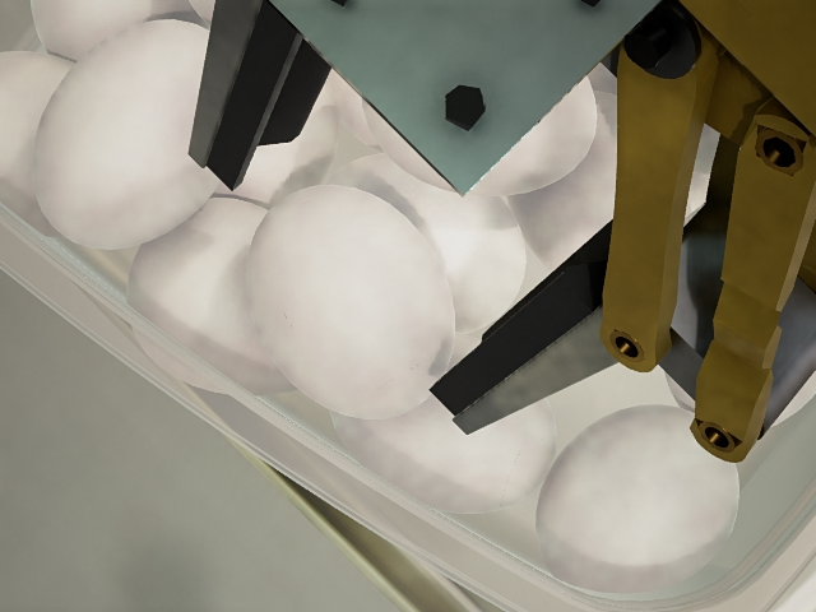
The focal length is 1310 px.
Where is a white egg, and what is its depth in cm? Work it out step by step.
Pixel: (358, 330)
Edges: (281, 199), (419, 405)
Span in the image = sqrt((419 - 281)^2 + (405 - 199)^2) = 248 px
Physical span ≈ 5.3 cm
Distance = focal length * physical span / span in the image = 1310 * 5.3 / 248 = 28.0 cm
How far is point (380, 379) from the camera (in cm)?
26.9
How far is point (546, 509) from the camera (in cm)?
29.9
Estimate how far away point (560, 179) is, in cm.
30.3
